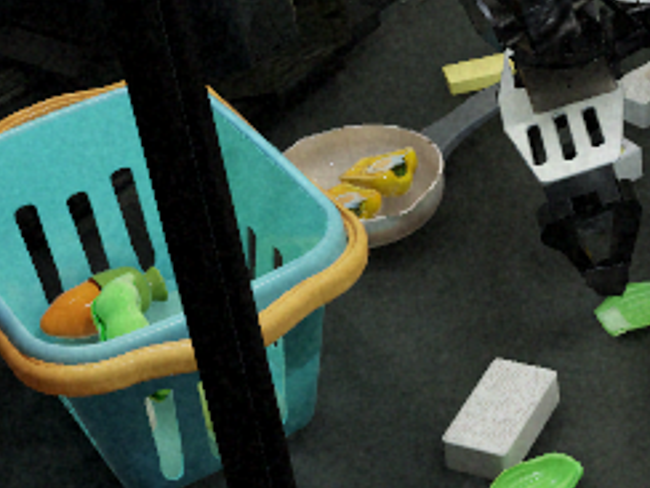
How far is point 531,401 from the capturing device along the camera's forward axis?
907 mm

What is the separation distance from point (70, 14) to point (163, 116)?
0.769 m

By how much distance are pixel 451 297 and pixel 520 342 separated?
63mm

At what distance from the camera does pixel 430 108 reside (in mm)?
1214

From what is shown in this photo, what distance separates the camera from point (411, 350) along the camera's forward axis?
3.255 feet

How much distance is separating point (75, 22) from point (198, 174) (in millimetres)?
756

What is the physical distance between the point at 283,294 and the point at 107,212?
239mm

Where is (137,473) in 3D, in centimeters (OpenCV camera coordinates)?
(-9.8, 12.0, 89.7)

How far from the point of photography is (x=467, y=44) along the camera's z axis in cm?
128.3

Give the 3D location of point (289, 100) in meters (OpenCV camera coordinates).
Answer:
(-0.027, -0.107, 1.256)

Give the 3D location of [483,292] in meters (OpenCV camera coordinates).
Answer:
(0.096, 0.029, 1.027)

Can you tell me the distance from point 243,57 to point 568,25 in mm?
426

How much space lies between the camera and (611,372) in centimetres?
95.0

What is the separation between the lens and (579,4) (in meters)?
0.845

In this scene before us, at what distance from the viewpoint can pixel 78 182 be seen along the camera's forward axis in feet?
3.395

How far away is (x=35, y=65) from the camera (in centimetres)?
129.8

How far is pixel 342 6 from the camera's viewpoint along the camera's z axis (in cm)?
129.3
